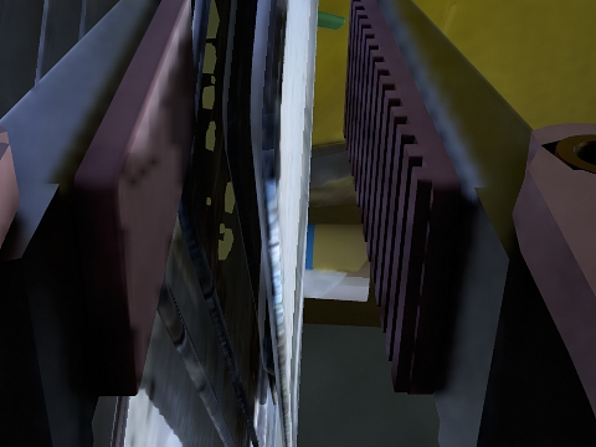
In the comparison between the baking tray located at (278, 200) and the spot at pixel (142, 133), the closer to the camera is the spot at pixel (142, 133).
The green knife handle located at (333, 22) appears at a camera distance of 34 inches.
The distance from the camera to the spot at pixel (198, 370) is 8 inches.
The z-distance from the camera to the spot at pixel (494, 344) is 2 inches.
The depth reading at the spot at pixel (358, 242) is 55 inches.
